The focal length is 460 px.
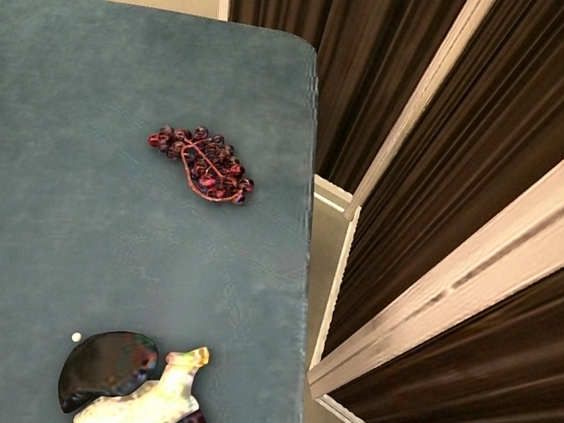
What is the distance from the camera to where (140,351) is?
1.474 feet

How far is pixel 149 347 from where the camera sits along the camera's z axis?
0.459m

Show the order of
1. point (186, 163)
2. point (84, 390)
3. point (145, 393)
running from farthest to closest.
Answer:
point (186, 163) > point (145, 393) > point (84, 390)

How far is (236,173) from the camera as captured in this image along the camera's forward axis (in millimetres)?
591

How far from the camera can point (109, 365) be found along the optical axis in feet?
1.403

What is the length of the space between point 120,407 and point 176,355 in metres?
0.069

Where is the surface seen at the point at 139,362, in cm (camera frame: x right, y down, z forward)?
(-13.6, 14.4, 44.2)

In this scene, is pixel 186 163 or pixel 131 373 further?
pixel 186 163

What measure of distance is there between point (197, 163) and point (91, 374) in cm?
27.0

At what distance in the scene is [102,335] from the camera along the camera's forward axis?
17.92 inches

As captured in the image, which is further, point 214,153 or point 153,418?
point 214,153

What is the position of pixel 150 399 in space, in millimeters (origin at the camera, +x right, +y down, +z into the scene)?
(-125, 179, 440)

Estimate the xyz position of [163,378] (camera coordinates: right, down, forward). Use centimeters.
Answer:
(-11.7, 16.4, 45.5)

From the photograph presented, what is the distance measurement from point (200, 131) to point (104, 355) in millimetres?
305

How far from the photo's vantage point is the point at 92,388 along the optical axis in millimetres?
415

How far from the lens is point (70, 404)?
42.4cm

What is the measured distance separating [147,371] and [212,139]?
30.4cm

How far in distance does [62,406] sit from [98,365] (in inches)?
2.02

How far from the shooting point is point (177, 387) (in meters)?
0.453

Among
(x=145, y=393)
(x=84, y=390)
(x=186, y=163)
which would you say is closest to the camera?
(x=84, y=390)

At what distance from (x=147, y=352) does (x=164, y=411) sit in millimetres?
57

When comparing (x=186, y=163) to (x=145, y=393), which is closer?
(x=145, y=393)

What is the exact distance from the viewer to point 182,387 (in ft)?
1.497
